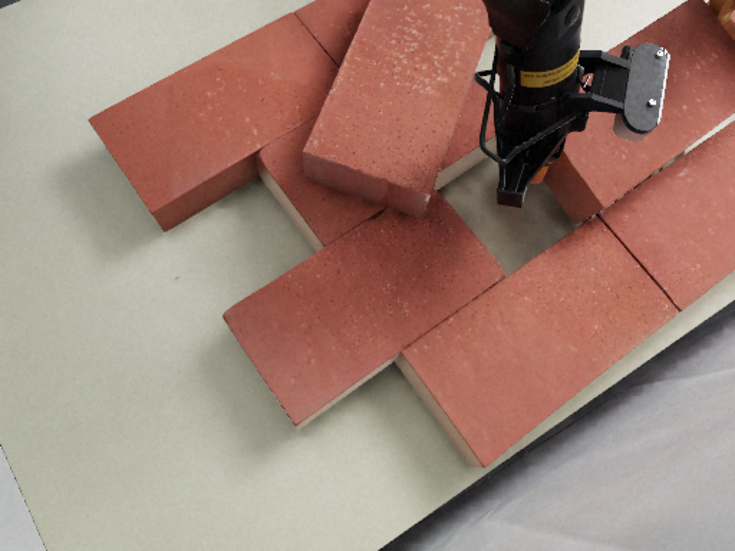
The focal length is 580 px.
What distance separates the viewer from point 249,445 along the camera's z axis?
1.715ft

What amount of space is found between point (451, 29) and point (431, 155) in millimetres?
141

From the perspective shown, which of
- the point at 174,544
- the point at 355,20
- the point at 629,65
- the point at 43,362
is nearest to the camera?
the point at 629,65

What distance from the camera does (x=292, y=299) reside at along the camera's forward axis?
516mm

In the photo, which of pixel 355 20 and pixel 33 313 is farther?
pixel 355 20

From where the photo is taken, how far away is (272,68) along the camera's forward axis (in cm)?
59.0

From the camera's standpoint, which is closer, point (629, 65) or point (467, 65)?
point (629, 65)

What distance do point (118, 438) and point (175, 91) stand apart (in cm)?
33.5

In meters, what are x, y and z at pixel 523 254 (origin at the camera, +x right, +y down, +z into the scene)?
(0.161, -0.022, 0.598)

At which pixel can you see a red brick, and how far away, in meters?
[391,81], 0.535 meters

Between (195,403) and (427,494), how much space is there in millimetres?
226

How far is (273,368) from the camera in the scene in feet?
1.62

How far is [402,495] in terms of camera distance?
518 mm

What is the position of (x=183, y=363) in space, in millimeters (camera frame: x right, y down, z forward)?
(-173, 83, 541)

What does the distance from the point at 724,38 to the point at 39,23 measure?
72.8cm

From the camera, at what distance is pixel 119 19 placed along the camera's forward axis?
0.66 meters

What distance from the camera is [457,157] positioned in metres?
0.57

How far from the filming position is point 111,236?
0.57 m
